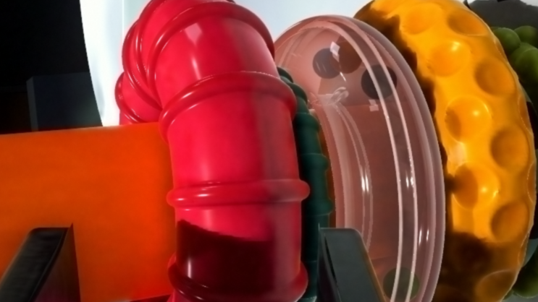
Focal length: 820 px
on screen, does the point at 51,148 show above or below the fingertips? above
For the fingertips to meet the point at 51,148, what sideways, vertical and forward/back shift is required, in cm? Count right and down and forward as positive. -3.0, -1.5, 2.7
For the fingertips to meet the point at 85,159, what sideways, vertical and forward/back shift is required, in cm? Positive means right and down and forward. -2.3, -1.3, 2.5
